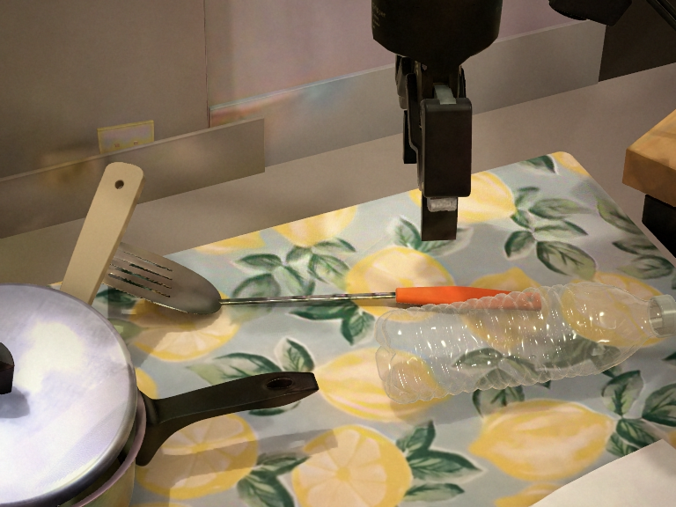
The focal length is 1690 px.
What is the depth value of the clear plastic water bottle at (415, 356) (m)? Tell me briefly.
Estimated at 1.05 metres.

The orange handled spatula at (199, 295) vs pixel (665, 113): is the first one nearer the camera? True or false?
true

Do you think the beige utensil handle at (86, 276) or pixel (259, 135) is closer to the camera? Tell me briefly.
That's the beige utensil handle at (86, 276).

